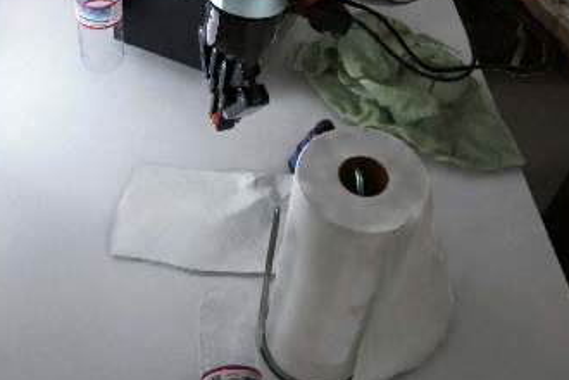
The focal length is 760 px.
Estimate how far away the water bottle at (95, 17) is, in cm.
105.4
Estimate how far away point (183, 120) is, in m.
1.078
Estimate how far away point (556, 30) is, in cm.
128.9
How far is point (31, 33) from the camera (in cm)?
118.4
